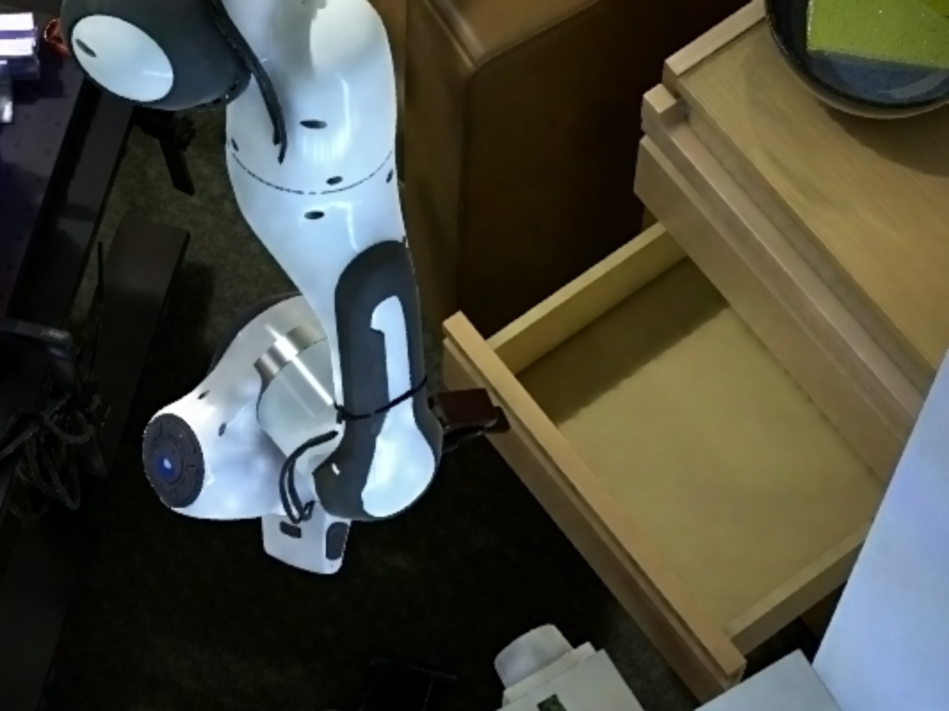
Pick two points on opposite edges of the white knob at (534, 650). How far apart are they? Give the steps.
Physical span ≈ 5.8 cm
Edges: (498, 671), (562, 634)
Span in the image = √((562 − 498)² + (671 − 634)²) = 74 px
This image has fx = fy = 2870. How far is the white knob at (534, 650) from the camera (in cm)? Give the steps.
Distance from the camera = focal length × physical span / span in the image = 2870 × 5.8 / 74 = 224.9 cm
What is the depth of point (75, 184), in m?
2.269
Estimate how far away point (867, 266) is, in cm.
223.0
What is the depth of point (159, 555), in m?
2.932
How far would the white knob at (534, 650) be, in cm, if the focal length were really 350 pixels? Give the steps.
Distance from the camera = focal length × physical span / span in the image = 350 × 5.8 / 74 = 27.4 cm
